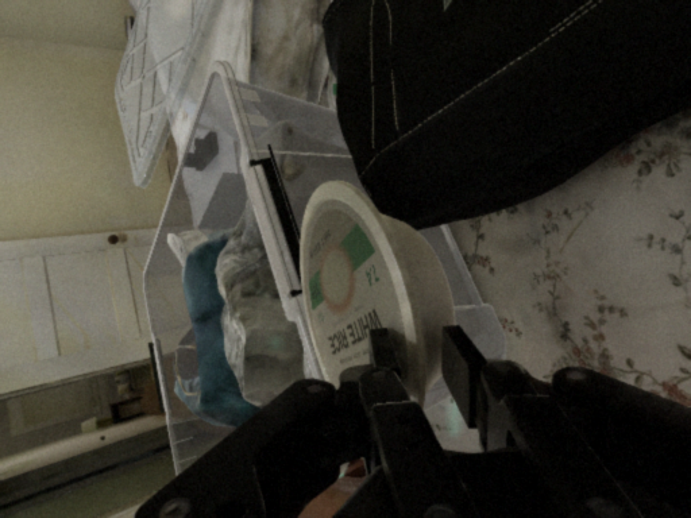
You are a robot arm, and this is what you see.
Work out how far the storage box lid near (150, 109) is from the camera's viewpoint. Report lengths in m. Leave out the unit. 0.741
Checking: how far is the spot at (410, 386) from my camera right now, in m? Leave out the unit. 0.156
Need depth of the spot at (529, 243) from the camera. Report lengths in m. Leave out the unit. 0.439
What distance separates the spot at (625, 240) from the camera, in m? Leave out the unit. 0.351
Between the spot at (340, 358) and the spot at (410, 449), which is nearer the lens? spot at (410, 449)
From the camera, how far is the spot at (563, 441), in m? Leave out the unit. 0.086
Has the spot at (637, 176) got more than 0.5 m of space between it and the camera? Reply YES or NO. NO
